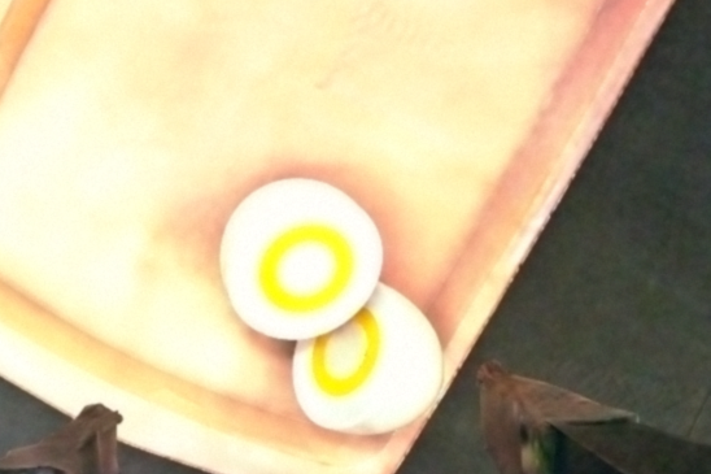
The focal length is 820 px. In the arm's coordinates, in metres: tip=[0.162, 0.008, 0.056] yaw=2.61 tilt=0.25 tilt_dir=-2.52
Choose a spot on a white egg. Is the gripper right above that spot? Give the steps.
White egg: pixel (288, 286)
Spot straight below the gripper: (266, 317)
Offset right in the picture ≈ 0.006 m
Offset up in the picture ≈ 0.008 m
Picture right, in the arm's axes = (cos(yaw), sin(yaw)) = (cos(2.61), sin(2.61)) = (-0.862, 0.507)
Picture up, in the arm's axes = (-sin(yaw), cos(yaw)) = (-0.507, -0.862)
Move = offset right · picture right + offset up · picture up = 0.006 · (-0.862, 0.507) + 0.008 · (-0.507, -0.862) = (-0.009, -0.004) m
Target = tip + move = (0.162, 0.008) + (-0.009, -0.004) = (0.153, 0.004) m
Length of the move = √((-0.009)² + (-0.004)²) = 0.010 m
Lined up (within 0.02 m)? 0.010 < 0.02, so yes
